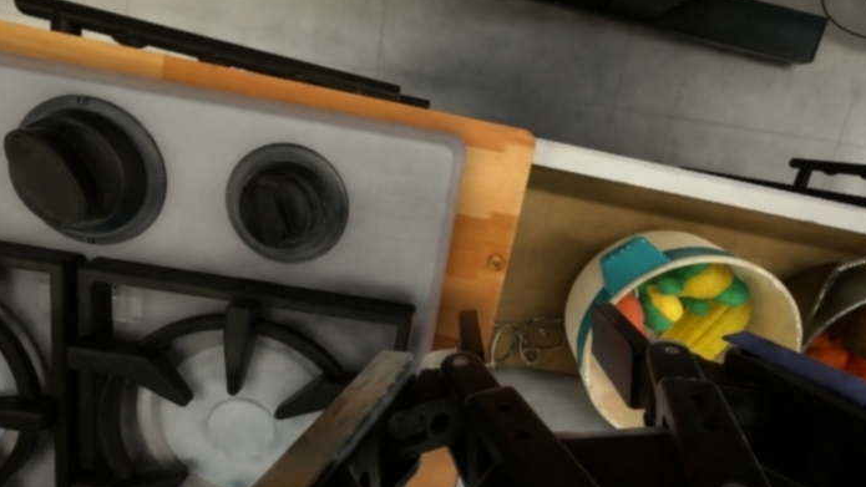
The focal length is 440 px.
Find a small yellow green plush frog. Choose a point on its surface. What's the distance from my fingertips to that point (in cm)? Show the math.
Where the fingertips would meet: pixel (535, 325), depth ≈ 17.0 cm
Small yellow green plush frog: pixel (675, 283), depth ≈ 26.8 cm
Forward = object depth − fingertip depth = 26.8 − 17.0 = 9.8 cm
Right of the fingertips ≈ 10.4 cm
Down from the fingertips ≈ -0.5 cm
Total distance = √(forward² + right² + down²) = √(9.8² + 10.4² + (-0.5)²) = 14.3 cm
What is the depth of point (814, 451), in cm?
10.0
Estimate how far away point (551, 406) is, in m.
0.29
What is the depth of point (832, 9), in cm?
71.4
